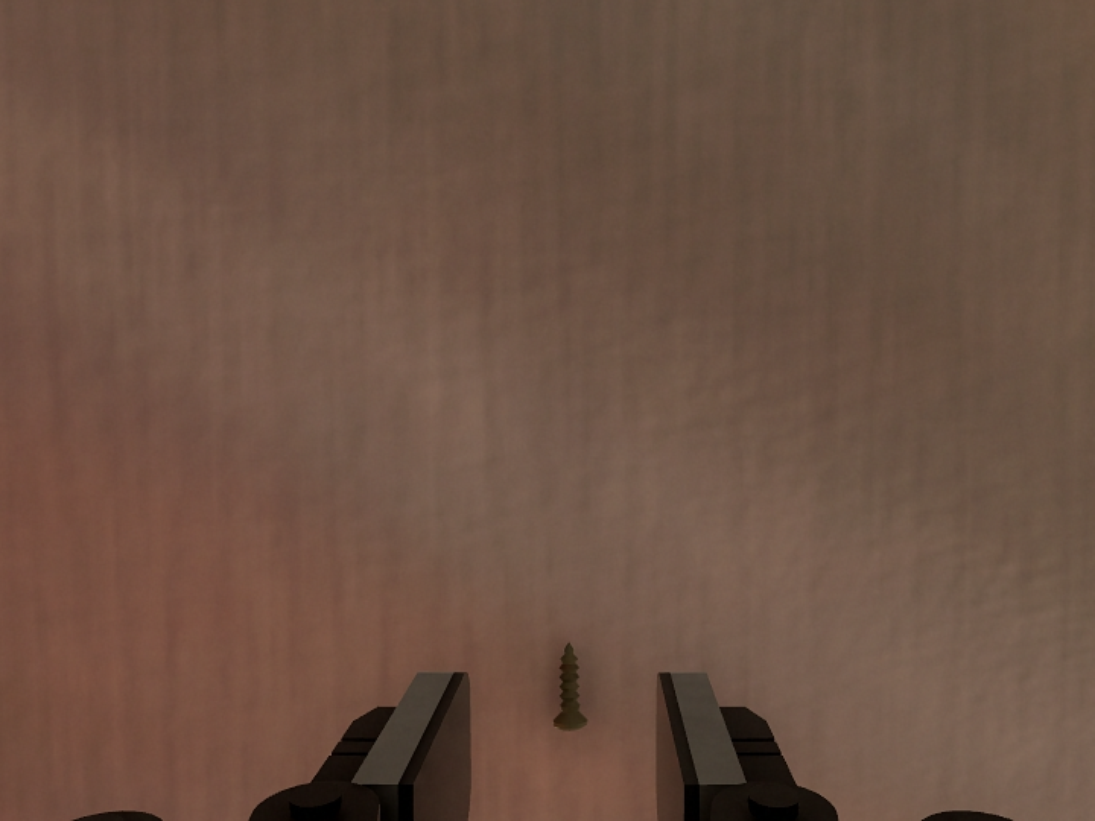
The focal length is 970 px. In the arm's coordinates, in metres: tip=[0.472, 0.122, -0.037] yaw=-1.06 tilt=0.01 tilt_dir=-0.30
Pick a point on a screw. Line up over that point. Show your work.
Screw: pixel (569, 709)
Where the gripper would land: (570, 663)
Offset right in the picture ≈ -0.001 m
Offset up in the picture ≈ -0.008 m
Picture right, in the arm's axes = (cos(yaw), sin(yaw)) = (cos(-1.06), sin(-1.06)) = (0.489, -0.872)
Picture up, in the arm's axes = (-sin(yaw), cos(yaw)) = (0.872, 0.489)
Move = offset right × picture right + offset up × picture up = -0.001 × (0.489, -0.872) + (-0.008) × (0.872, 0.489) = (-0.007, -0.003) m
Goal = tip + move = (0.472, 0.122) + (-0.007, -0.003) = (0.465, 0.119) m
Distance to move = √((-0.007)² + (-0.003)²) = 0.008 m
Lined up already (within 0.02 m)? 0.008 < 0.02, so yes
